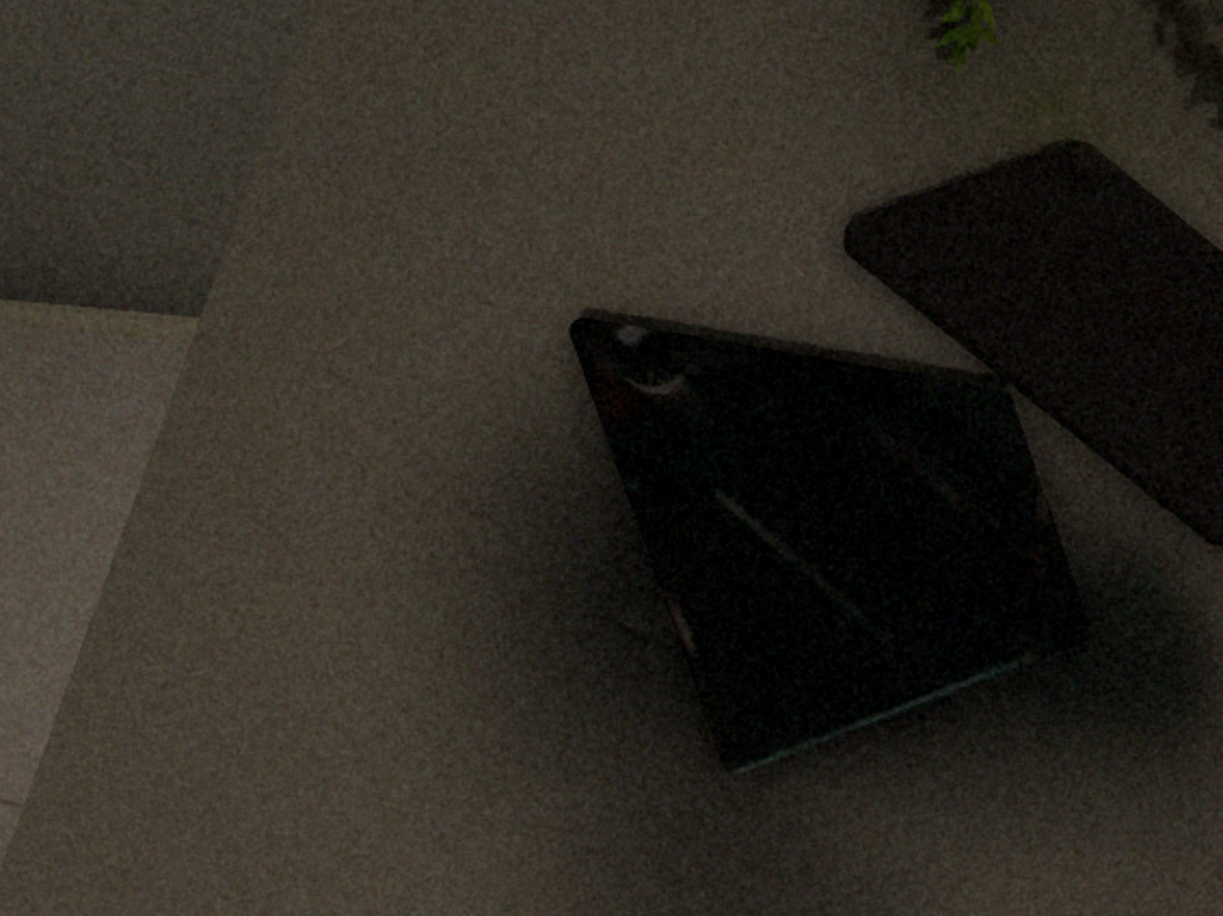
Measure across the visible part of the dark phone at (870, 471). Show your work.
Actual span ≈ 13.1 cm
Opposite edges: (646, 551), (1019, 419)
Span in pixels = sqrt((1019 - 646)^2 + (551 - 419)^2) = 396 px
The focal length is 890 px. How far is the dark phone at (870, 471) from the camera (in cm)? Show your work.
Depth = focal length * actual span / span in pixels = 890 * 13.1 / 396 = 29.4 cm
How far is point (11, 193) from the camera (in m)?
1.018
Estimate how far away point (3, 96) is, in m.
0.833
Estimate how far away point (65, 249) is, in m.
1.139
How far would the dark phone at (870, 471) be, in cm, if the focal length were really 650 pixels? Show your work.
Depth = focal length * actual span / span in pixels = 650 * 13.1 / 396 = 21.5 cm
